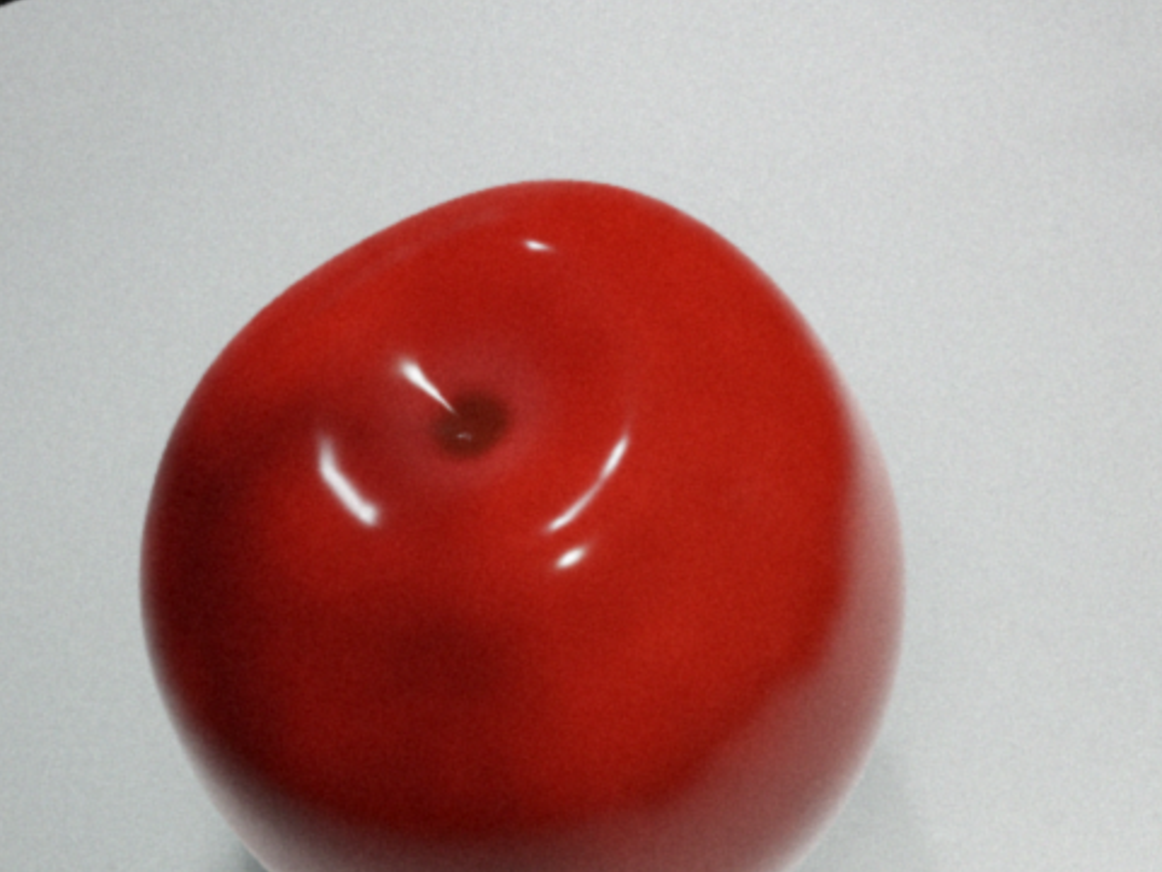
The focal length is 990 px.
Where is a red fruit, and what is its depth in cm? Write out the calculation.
Location: (624, 484)
Opposite edges: (187, 760), (869, 419)
Size in pixels = sqrt((869 - 187)**2 + (760 - 419)**2) = 762 px
True size ~ 6.0 cm
Depth = focal length * true size / size in pixels = 990 * 6.0 / 762 = 7.8 cm
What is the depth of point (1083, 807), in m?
0.12
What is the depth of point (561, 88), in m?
0.23
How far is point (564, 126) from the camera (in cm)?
21.9
